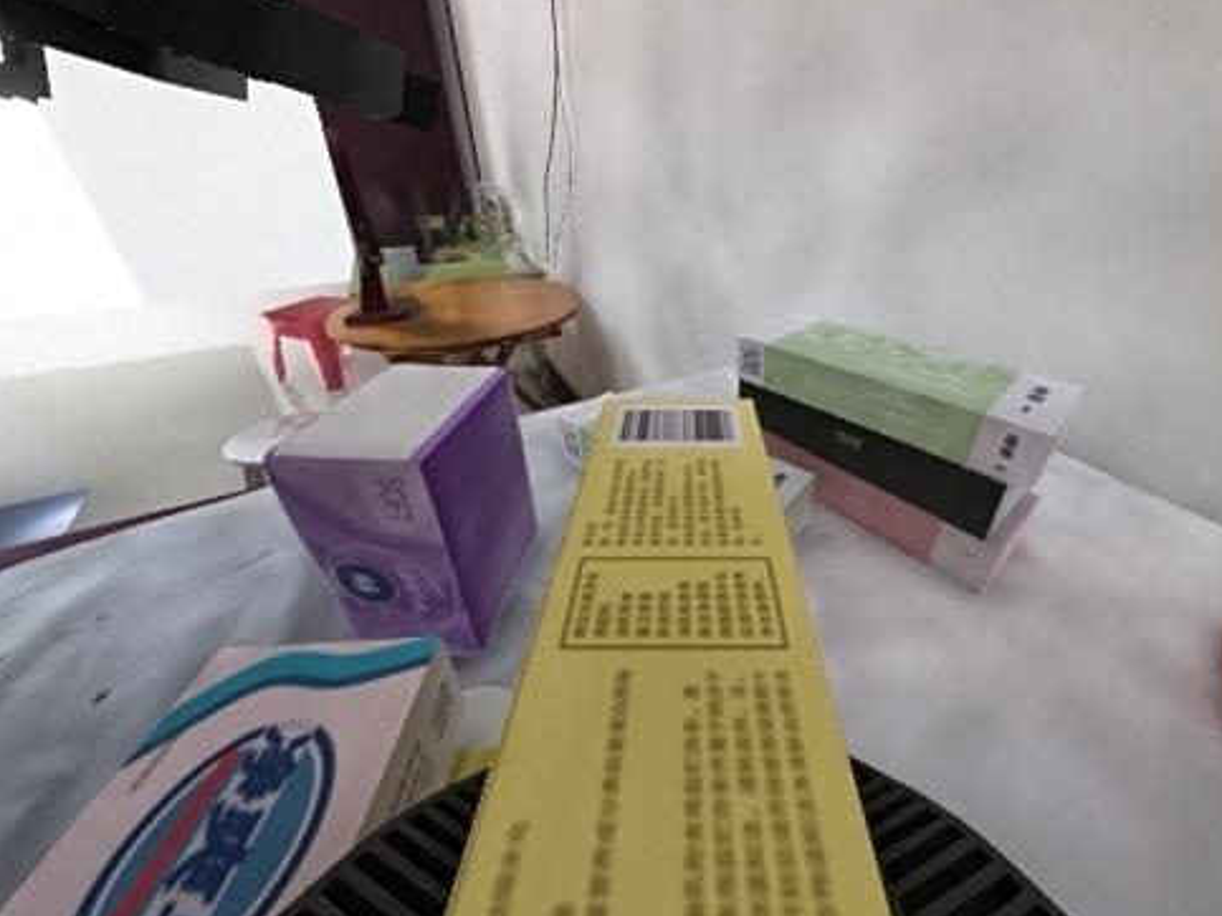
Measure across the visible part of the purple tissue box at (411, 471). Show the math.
Real size ≈ 13.4 cm
Edge pixels: (362, 385), (498, 620)
Apparent size = √((498 − 362)² + (620 − 385)²) = 272 px
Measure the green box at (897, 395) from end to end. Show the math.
Real size ≈ 18.5 cm
Edge pixels: (736, 353), (1059, 439)
Apparent size = √((1059 − 736)² + (439 − 353)²) = 334 px
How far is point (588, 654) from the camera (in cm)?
6.8
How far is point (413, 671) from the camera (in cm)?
12.7
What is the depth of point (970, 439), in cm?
24.7
